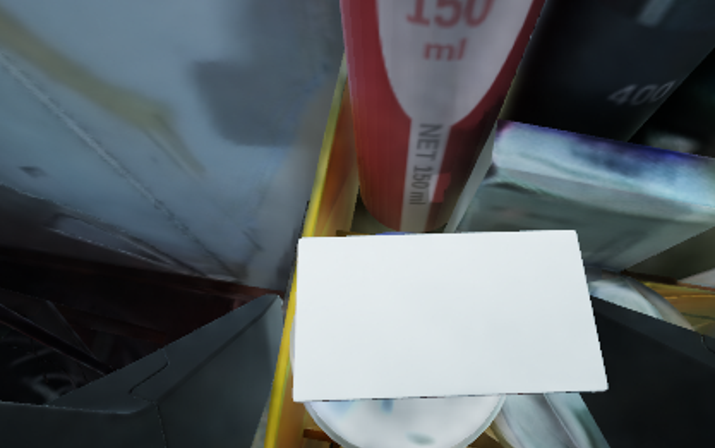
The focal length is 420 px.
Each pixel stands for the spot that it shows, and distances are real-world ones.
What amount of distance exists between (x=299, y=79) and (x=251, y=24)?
43 millimetres

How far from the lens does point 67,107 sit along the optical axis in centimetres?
34.3

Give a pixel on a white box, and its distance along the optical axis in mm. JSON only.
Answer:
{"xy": [432, 284], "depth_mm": 62}

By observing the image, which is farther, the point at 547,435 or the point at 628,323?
the point at 547,435

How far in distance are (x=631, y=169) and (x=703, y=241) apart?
0.276ft

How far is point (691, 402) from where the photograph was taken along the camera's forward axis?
6.1 centimetres

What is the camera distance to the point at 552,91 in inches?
5.60

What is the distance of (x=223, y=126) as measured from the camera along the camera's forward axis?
32.7 cm

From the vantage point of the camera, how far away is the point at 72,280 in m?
1.213

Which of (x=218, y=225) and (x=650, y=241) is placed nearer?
(x=650, y=241)

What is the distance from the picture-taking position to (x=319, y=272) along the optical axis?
0.209ft

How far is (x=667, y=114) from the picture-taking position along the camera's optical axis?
150mm

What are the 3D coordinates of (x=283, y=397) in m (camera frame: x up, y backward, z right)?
(-0.065, -0.159, -0.028)

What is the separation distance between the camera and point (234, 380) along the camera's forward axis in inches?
3.04

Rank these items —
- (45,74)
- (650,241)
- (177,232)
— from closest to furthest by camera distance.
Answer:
(650,241) → (45,74) → (177,232)

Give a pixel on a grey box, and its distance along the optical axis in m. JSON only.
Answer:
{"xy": [631, 184], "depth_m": 0.125}

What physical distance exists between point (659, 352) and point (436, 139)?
10.5 cm

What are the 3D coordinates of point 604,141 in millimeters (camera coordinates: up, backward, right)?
(26, -131, 80)

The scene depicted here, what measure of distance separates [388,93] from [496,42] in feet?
0.124
